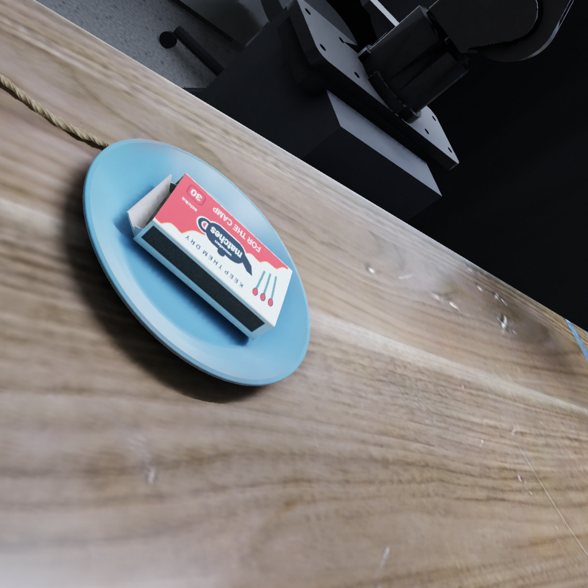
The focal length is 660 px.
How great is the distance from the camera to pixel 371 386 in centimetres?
28.8

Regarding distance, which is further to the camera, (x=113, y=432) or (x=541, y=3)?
(x=541, y=3)

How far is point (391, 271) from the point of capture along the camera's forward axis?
375 mm

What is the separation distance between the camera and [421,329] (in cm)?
36.3

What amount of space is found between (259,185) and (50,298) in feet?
0.485

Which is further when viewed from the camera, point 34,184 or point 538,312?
point 538,312

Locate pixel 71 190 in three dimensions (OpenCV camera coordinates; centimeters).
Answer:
(-7.1, -3.3, 21.1)

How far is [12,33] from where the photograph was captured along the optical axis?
232mm

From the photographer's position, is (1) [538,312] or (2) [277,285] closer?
(2) [277,285]

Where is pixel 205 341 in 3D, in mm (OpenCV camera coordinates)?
(-29, 16, 214)

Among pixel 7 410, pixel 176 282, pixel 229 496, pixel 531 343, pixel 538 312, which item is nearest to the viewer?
pixel 7 410

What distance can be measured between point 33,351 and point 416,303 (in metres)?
0.251

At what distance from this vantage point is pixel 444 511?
278mm

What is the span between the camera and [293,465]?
0.725ft

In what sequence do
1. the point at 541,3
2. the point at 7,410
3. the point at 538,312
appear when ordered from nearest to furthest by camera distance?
the point at 7,410
the point at 541,3
the point at 538,312

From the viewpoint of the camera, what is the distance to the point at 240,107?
1.742ft

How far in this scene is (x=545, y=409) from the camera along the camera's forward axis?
1.475 ft

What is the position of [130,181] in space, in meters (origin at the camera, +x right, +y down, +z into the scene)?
(-0.056, -0.039, 0.226)

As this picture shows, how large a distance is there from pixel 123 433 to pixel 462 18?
1.291ft

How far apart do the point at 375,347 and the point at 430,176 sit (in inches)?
11.22

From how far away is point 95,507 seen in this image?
0.158 m

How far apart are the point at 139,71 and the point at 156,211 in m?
0.089

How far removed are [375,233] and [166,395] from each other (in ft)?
0.726
